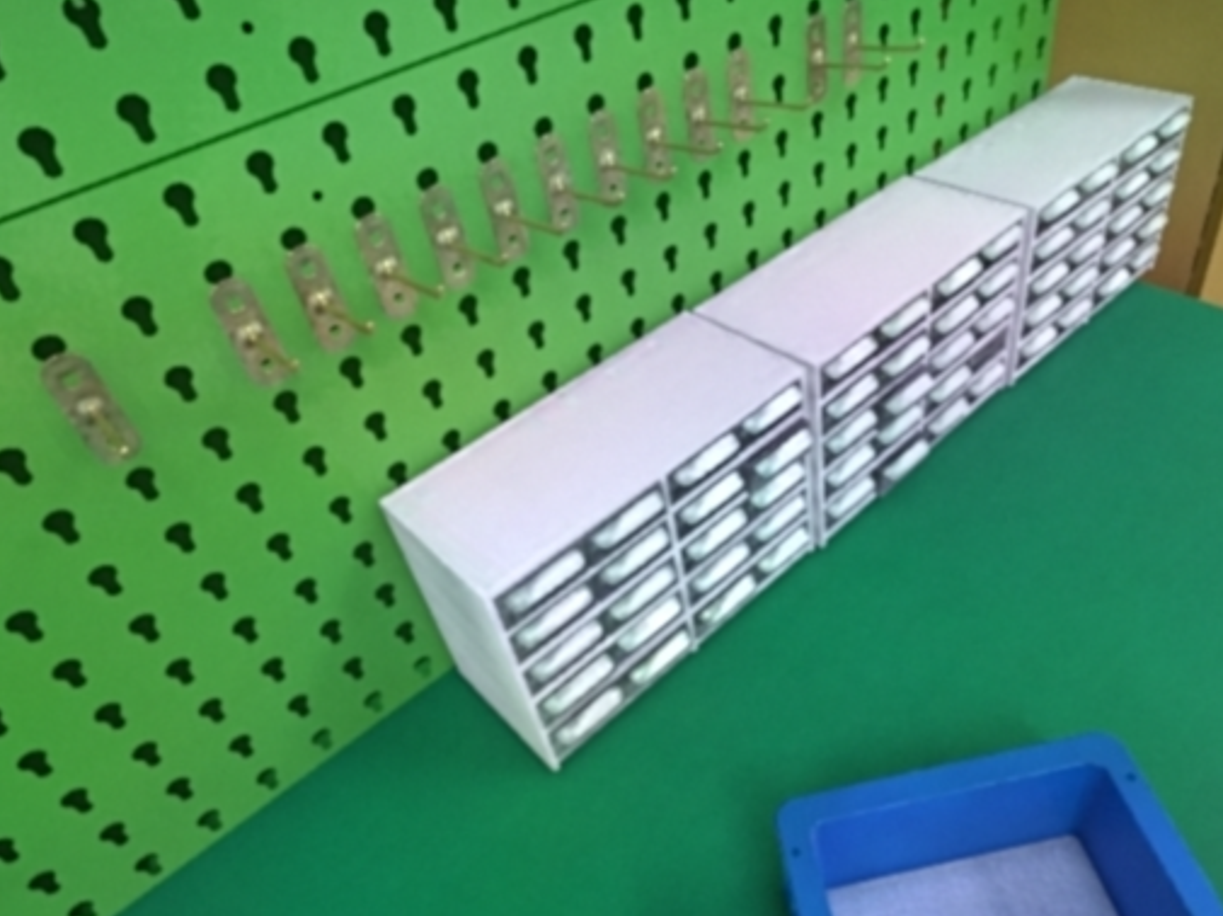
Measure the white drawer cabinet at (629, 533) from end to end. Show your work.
True size ≈ 36.0 cm
Edges: (448, 647), (809, 421)
Apparent size = √((809 − 448)² + (647 − 421)²) = 426 px
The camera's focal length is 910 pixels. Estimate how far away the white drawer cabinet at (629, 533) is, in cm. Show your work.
Distance from the camera = focal length × true size ÷ apparent size = 910 × 36.0 ÷ 426 = 76.9 cm
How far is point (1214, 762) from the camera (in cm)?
69.1
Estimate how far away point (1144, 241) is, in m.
1.14
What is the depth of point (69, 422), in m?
0.54
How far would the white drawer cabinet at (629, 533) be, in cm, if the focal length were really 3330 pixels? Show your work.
Distance from the camera = focal length × true size ÷ apparent size = 3330 × 36.0 ÷ 426 = 281.4 cm
